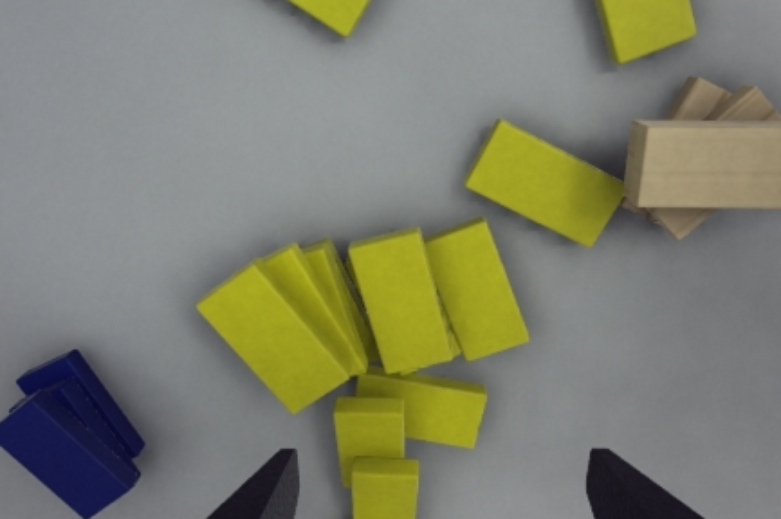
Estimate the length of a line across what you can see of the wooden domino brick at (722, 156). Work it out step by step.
True size ≈ 2.1 cm
Opposite edges: (721, 207), (723, 122)
Size in the image = √((723 - 721)² + (207 - 122)²) = 85 px
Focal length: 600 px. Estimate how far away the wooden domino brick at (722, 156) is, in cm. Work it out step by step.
Depth = focal length · true size / size in the image = 600 · 2.1 / 85 = 14.8 cm
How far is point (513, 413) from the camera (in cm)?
20.4
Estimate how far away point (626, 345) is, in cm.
19.4
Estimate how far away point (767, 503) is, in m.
0.212
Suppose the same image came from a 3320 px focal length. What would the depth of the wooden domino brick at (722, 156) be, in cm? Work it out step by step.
Depth = focal length · true size / size in the image = 3320 · 2.1 / 85 = 82.0 cm
